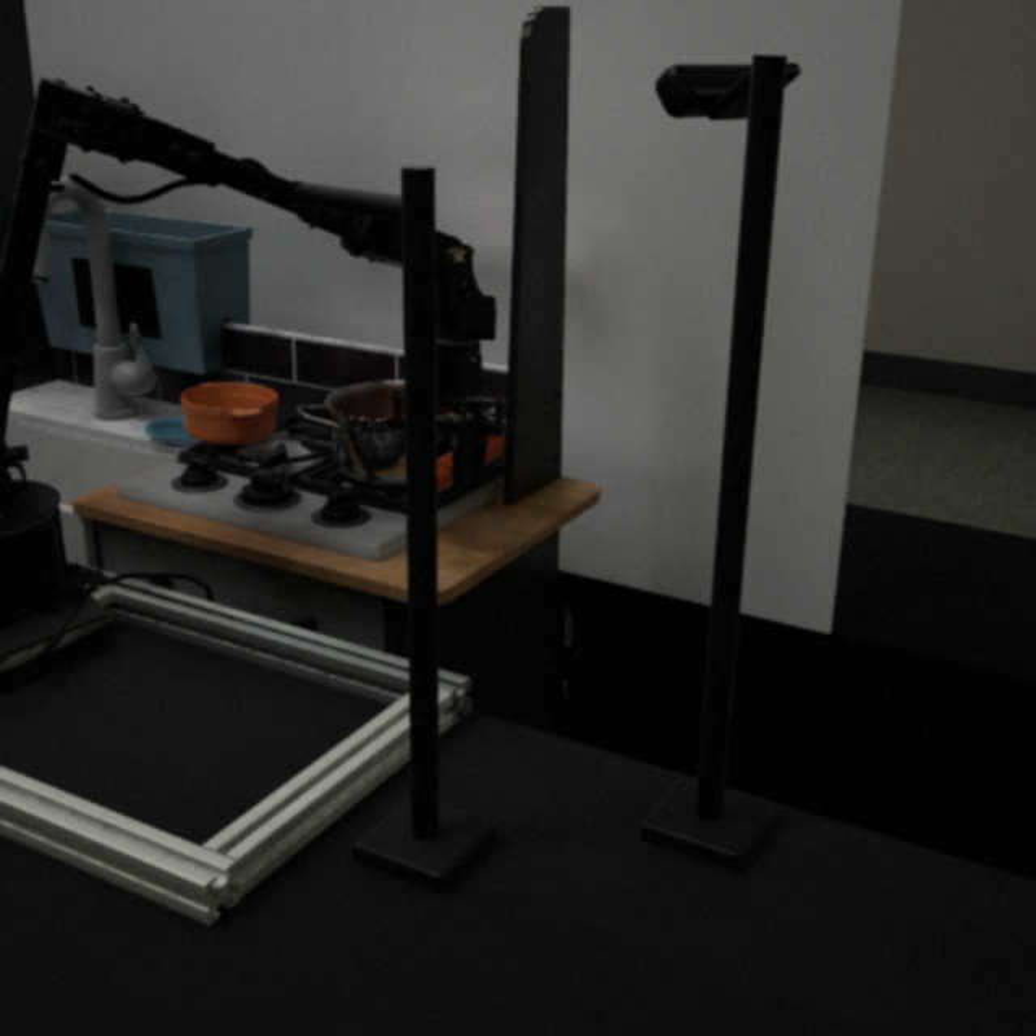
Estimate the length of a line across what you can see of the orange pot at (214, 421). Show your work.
Actual size ≈ 8.3 cm
Edge pixels: (184, 413), (274, 413)
Size in the image = 274 − 184 = 90 px
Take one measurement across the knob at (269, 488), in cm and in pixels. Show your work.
Actual size ≈ 4.4 cm
Edge pixels: (242, 488), (292, 488)
Size in the image = 292 − 242 = 50 px
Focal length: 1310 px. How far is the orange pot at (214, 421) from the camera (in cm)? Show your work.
Depth = focal length × actual size / size in the image = 1310 × 8.3 / 90 = 120.8 cm
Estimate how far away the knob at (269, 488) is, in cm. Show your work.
Depth = focal length × actual size / size in the image = 1310 × 4.4 / 50 = 115.3 cm
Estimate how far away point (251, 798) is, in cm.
78.8
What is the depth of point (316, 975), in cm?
64.6
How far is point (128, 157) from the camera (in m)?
0.859
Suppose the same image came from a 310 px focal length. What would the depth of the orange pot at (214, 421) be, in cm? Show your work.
Depth = focal length × actual size / size in the image = 310 × 8.3 / 90 = 28.6 cm
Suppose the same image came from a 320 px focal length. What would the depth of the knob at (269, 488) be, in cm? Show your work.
Depth = focal length × actual size / size in the image = 320 × 4.4 / 50 = 28.2 cm
